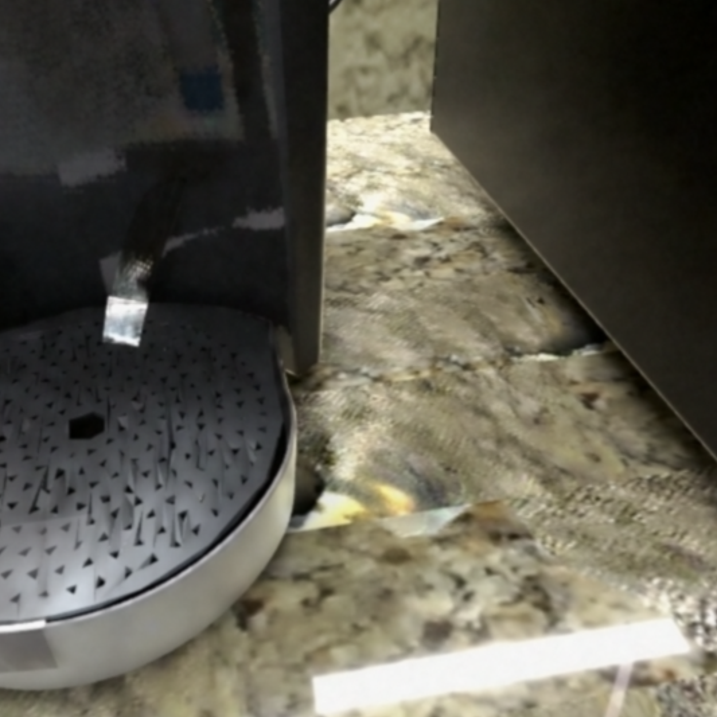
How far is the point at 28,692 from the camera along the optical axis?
0.166 m

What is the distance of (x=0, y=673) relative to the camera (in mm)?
157

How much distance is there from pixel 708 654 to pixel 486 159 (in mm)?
222

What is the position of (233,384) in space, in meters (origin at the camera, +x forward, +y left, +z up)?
(0.204, 0.038, -0.007)

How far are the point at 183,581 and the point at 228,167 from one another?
0.122 m

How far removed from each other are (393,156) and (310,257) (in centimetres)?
21.8

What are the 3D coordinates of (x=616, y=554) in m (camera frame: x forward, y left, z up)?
(0.200, -0.071, -0.055)

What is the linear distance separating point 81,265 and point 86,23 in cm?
7.9

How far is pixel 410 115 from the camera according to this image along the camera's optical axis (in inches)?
18.83

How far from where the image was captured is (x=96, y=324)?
0.753 feet

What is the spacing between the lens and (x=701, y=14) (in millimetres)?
177

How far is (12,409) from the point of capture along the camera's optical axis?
0.196 m

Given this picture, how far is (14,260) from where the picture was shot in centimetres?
22.2

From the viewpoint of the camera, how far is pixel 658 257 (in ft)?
0.683

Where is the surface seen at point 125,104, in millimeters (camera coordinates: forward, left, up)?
(200, 70, 76)

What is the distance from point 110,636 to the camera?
153mm
